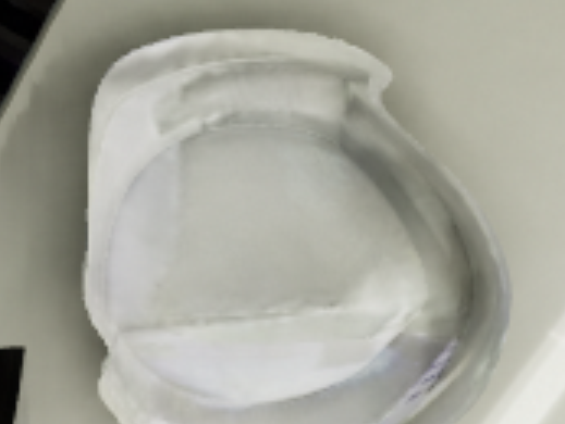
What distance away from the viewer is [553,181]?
0.22m

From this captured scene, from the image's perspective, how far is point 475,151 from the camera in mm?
213

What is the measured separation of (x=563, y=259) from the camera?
0.731 feet

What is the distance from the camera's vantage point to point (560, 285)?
0.737ft

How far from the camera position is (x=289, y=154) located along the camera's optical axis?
204mm

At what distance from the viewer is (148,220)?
0.20 metres

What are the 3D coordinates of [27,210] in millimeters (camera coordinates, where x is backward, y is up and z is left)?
(-202, 0, 50)

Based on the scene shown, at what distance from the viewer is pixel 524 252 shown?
0.22 m

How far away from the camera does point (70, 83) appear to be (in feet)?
0.64

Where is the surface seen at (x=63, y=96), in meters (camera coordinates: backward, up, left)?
(-0.197, 0.022, 0.042)

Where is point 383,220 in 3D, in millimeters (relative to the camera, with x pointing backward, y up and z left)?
(-205, -2, -19)

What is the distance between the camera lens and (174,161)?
20.0cm
